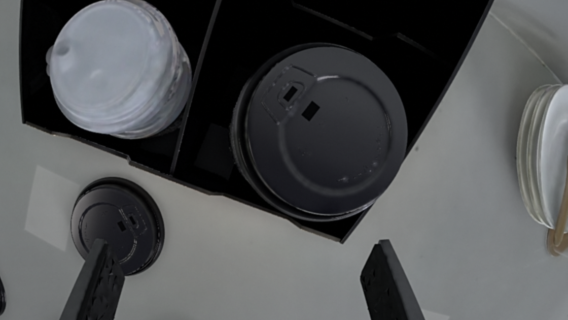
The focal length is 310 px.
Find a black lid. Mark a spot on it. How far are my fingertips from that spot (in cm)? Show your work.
Where the fingertips would meet: at (242, 266), depth: about 11.1 cm
Black lid: at (329, 142), depth: about 13.6 cm
Forward = object depth - fingertip depth = 13.6 - 11.1 = 2.5 cm
Right of the fingertips: about 4.0 cm
Down from the fingertips: about -4.9 cm
Straight-line distance = sqrt(forward^2 + right^2 + down^2) = sqrt(2.5^2 + 4.0^2 + (-4.9)^2) = 6.8 cm
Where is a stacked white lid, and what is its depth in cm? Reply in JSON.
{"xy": [92, 55], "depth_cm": 16.1}
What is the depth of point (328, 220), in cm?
15.3
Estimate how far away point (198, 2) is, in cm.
18.7
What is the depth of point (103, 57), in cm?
16.2
